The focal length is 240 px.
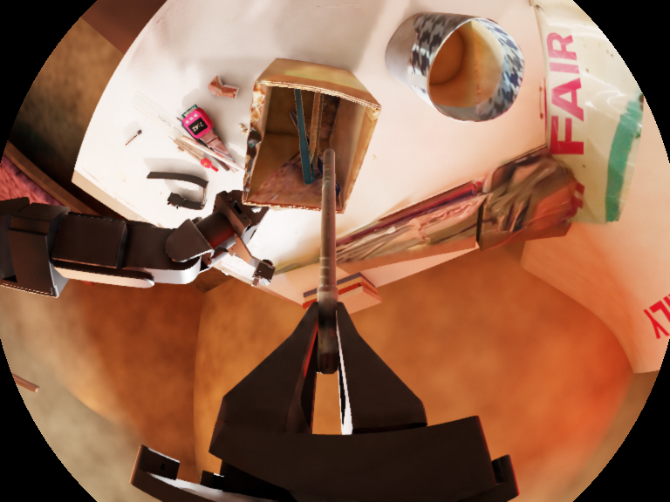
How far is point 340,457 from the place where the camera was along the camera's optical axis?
4.0cm

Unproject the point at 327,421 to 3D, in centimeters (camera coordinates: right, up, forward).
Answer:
(-3.8, -87.8, 101.1)

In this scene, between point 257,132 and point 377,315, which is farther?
point 377,315

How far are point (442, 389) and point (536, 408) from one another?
0.44m

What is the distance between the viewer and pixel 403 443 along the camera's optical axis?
0.137 feet

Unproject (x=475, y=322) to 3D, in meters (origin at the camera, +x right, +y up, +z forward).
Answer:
(0.621, -0.314, 0.894)

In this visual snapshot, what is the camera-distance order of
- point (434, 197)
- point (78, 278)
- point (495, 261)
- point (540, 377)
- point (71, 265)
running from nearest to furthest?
point (71, 265), point (78, 278), point (434, 197), point (540, 377), point (495, 261)

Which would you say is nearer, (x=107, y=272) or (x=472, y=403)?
(x=107, y=272)

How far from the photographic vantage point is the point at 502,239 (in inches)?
20.15

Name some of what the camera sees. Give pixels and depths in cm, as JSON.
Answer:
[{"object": "shiny brown packet", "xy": [525, 180], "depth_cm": 41.4}, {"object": "houndstooth cylinder", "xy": [465, 79], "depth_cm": 24.2}, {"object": "teal stick", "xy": [307, 171], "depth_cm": 25.9}, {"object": "clear plastic ruler", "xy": [138, 100], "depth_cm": 22.6}]

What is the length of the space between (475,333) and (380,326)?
1.521 ft

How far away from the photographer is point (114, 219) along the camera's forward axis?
21.3cm

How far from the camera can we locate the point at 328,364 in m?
0.10

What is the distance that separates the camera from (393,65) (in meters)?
0.23

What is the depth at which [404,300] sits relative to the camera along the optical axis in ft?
3.73

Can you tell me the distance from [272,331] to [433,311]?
1.03 meters

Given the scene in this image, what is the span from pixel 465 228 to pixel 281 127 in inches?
18.17

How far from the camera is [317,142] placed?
266mm
